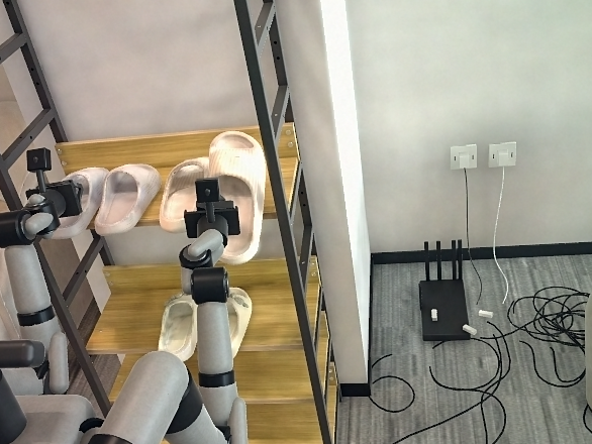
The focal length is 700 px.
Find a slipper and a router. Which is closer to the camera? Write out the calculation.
Slipper: pixel (131, 199), depth ~ 152.0 cm
Router: pixel (447, 309), depth ~ 232.3 cm
Comparison: 152.0 < 232.3
Answer: slipper
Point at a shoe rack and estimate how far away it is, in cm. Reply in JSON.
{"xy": [287, 396], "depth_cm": 176.1}
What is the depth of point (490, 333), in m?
2.245
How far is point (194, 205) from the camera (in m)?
1.455
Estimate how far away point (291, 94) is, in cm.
158.2
